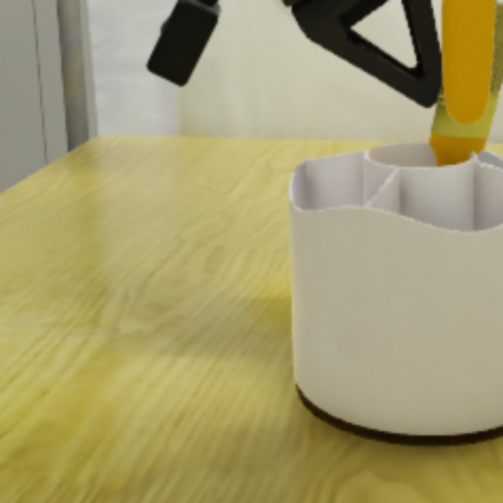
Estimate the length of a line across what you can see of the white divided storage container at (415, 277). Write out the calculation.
Physical span ≈ 14.3 cm
Opposite edges: (423, 142), (423, 445)
Span in pixels = 445 - 142 = 303 px
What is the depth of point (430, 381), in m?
0.45
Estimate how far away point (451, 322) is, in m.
0.45
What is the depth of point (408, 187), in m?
0.47
